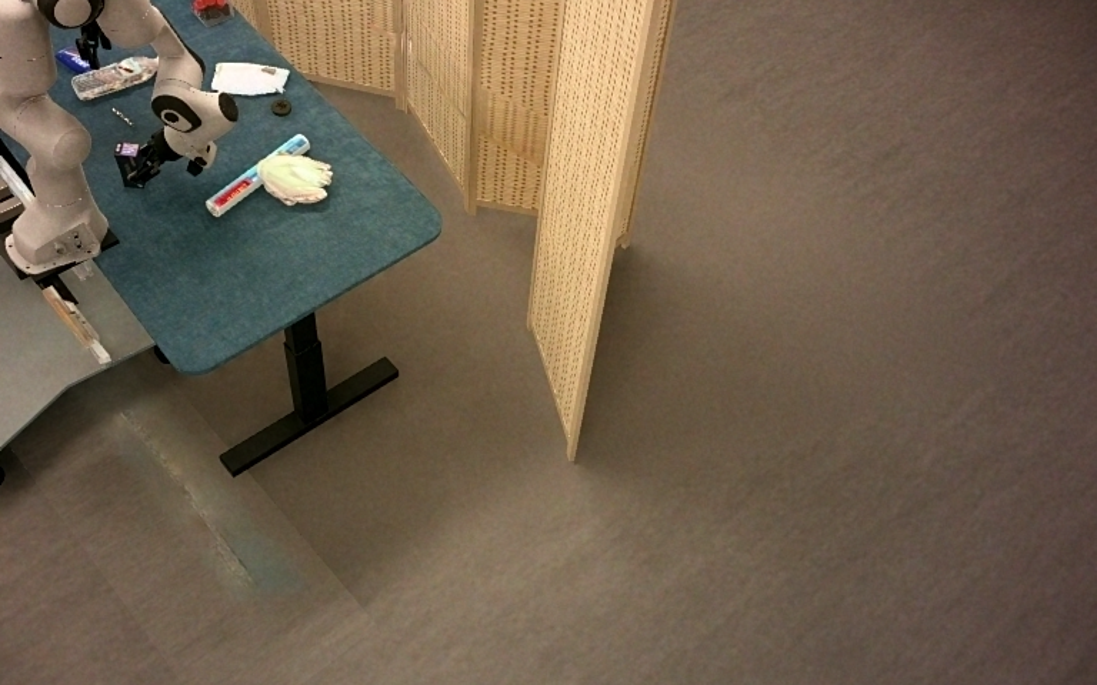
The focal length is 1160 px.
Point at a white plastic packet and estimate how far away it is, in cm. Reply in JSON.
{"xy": [267, 77], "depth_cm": 302.0}
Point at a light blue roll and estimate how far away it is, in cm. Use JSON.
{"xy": [234, 191], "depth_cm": 274.9}
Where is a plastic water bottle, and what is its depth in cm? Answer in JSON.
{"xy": [100, 79], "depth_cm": 291.3}
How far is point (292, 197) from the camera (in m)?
2.756
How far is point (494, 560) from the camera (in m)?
3.096
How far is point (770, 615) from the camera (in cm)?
306.9
